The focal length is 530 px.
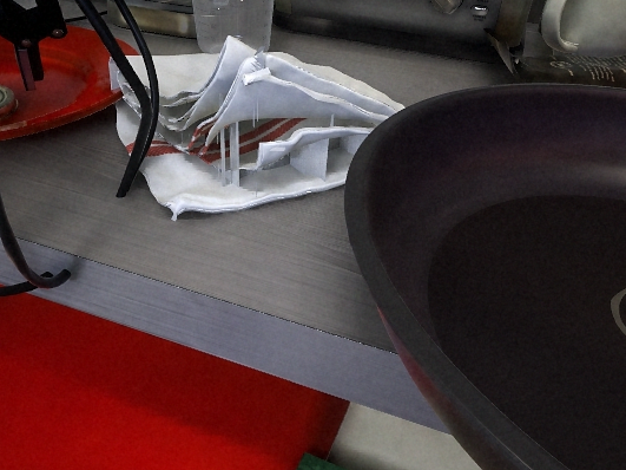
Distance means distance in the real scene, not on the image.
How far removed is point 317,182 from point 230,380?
183mm

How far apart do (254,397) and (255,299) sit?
0.19 metres

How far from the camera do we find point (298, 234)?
0.28m

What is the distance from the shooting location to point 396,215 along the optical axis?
0.26 meters

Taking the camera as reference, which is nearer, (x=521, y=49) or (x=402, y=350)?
(x=402, y=350)

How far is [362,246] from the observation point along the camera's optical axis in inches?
6.91

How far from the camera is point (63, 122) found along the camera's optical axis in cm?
31.9

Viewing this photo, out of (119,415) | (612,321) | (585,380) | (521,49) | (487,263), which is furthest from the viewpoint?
(521,49)

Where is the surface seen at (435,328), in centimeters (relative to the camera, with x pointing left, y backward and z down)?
(-5.1, -22.3, 3.9)

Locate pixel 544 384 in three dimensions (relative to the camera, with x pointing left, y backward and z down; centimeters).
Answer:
(-8.7, -20.2, 5.6)

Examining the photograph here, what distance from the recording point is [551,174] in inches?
13.01

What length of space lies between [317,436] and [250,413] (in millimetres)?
51

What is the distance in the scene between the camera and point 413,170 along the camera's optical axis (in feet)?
0.92

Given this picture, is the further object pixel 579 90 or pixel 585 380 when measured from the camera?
pixel 579 90

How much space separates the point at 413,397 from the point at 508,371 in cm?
4.2

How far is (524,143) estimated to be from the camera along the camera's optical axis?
0.33 m

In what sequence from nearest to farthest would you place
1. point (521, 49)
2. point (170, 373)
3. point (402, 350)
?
point (402, 350), point (170, 373), point (521, 49)

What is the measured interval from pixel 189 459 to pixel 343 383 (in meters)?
0.17

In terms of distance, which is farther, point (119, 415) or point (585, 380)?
point (119, 415)

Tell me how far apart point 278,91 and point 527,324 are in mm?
158

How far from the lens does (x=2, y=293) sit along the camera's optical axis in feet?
0.78

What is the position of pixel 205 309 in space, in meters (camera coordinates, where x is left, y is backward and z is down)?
(0.049, -0.242, 0.034)

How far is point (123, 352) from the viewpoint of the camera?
1.389 feet
